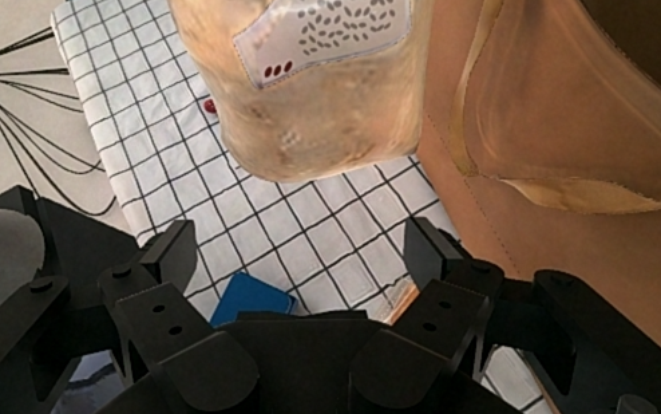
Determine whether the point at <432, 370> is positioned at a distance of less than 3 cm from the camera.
nope
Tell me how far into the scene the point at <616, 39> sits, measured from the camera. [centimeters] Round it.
about 29 cm
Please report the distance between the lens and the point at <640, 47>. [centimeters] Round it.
about 28 cm
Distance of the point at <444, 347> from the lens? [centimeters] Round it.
about 7 cm
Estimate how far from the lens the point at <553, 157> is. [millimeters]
about 227 mm
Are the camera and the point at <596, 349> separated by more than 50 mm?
yep
